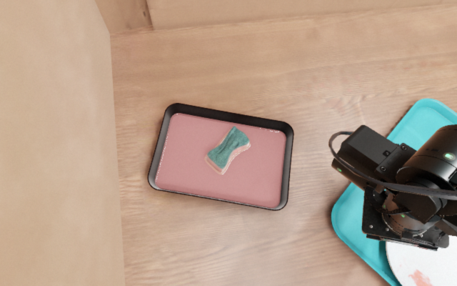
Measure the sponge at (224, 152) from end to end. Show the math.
True size ≈ 9.9 cm
Edges: (210, 167), (244, 133)
Size in the image = √((244 − 210)² + (167 − 133)²) = 48 px
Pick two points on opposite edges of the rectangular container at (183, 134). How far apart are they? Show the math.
True size ≈ 27.2 cm
Edges: (156, 144), (290, 168)
Size in the image = √((290 − 156)² + (168 − 144)²) = 136 px
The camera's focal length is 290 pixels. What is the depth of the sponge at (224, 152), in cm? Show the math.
Depth = focal length × true size ÷ size in the image = 290 × 9.9 ÷ 48 = 59.8 cm
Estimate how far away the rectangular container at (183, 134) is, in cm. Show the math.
Depth = focal length × true size ÷ size in the image = 290 × 27.2 ÷ 136 = 58.0 cm
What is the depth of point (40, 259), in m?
0.27
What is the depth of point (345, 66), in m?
0.72
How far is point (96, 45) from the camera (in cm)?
57.5
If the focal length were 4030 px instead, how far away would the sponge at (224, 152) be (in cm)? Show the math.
Depth = focal length × true size ÷ size in the image = 4030 × 9.9 ÷ 48 = 831.2 cm
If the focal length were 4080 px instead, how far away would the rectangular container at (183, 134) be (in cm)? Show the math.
Depth = focal length × true size ÷ size in the image = 4080 × 27.2 ÷ 136 = 816.0 cm
